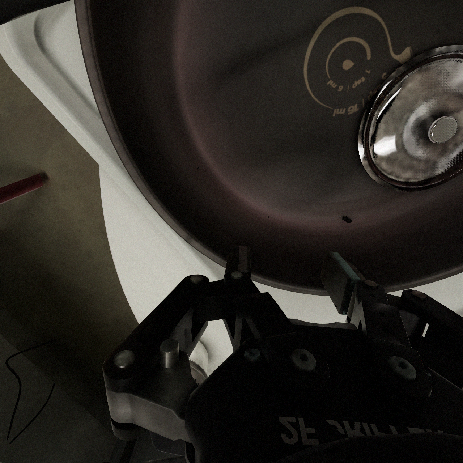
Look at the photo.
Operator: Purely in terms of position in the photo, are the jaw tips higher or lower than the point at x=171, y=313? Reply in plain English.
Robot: The jaw tips are higher in the photo.
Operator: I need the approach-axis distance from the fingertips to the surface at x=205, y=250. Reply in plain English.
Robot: The surface at x=205, y=250: 1.5 cm.
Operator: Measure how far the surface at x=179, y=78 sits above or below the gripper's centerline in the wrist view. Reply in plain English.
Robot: Go 11.7 cm up.
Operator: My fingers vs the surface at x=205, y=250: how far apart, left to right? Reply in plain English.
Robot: That's 5.5 cm left.
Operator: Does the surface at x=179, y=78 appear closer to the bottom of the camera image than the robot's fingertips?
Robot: No.
